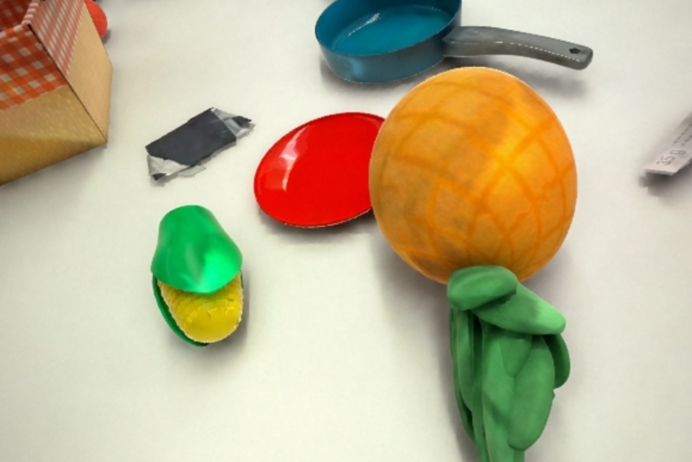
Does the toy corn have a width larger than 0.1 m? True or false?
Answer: False.
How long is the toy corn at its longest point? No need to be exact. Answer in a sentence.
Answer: It's 0.07 m long.
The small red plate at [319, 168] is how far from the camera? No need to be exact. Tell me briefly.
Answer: Looks like 0.28 m.
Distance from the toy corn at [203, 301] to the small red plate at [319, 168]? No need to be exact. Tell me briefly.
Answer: Looks like 0.12 m.
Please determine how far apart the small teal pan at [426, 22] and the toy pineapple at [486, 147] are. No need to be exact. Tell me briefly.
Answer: About 0.26 m.
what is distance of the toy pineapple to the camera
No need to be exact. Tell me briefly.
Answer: Close to 0.16 m.
